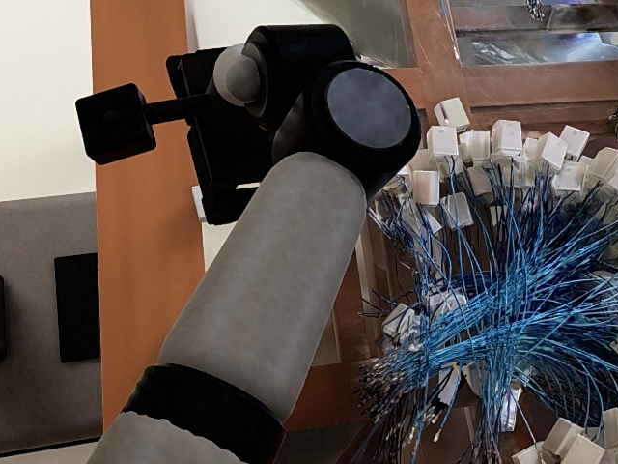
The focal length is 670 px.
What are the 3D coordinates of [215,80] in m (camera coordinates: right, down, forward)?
(-0.058, -0.093, 0.418)

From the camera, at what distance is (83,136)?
0.433 m

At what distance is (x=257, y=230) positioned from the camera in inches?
11.50

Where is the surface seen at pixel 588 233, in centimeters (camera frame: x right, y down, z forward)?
(27.9, 0.1, 66.8)

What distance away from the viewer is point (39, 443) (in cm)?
121.3

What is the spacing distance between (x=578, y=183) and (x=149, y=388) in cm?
52.7

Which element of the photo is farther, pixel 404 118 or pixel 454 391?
pixel 454 391

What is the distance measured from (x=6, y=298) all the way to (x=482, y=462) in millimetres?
975

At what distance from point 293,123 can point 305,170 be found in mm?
35

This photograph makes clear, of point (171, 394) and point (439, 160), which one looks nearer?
point (171, 394)

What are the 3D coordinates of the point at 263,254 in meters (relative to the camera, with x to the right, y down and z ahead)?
(-0.019, 0.010, 0.283)

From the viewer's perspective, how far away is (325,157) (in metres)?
0.318

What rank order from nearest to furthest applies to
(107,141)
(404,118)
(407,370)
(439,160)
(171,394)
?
(171,394) < (404,118) < (107,141) < (407,370) < (439,160)

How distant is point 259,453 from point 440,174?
1.585 feet

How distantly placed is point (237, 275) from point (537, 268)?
449mm

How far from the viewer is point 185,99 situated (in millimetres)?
444

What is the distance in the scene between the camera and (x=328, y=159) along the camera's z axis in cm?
31.7

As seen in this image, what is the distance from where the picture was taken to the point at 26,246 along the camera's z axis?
128.9 cm

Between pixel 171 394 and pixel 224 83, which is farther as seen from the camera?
pixel 224 83

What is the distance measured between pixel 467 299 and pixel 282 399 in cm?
40.1

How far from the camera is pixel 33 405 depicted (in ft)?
3.974

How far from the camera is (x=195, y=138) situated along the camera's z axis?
0.475 m

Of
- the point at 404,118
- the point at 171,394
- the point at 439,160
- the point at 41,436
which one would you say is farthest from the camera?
the point at 41,436
